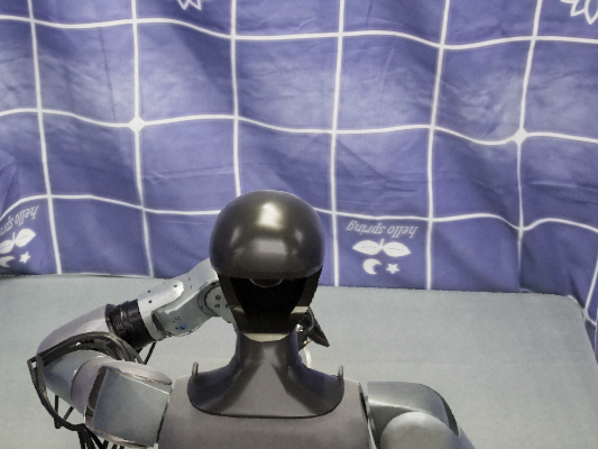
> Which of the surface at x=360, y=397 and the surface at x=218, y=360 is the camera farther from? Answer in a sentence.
The surface at x=218, y=360 sits farther back.
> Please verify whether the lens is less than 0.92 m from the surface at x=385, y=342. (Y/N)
N.
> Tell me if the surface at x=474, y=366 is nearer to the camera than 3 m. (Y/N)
Y.
